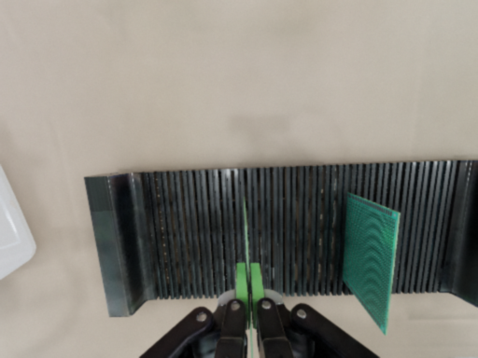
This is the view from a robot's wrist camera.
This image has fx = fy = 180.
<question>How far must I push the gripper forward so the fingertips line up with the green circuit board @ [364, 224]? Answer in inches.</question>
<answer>1.9 in in the pointing direction.</answer>
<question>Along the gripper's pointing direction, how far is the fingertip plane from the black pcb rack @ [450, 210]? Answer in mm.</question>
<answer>It's 82 mm.</answer>
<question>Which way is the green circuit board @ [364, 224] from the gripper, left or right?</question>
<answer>That's right.</answer>
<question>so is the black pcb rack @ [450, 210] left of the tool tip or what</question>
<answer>No</answer>
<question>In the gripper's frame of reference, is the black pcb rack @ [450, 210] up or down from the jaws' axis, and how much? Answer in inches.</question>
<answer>Go 1.1 in up.</answer>
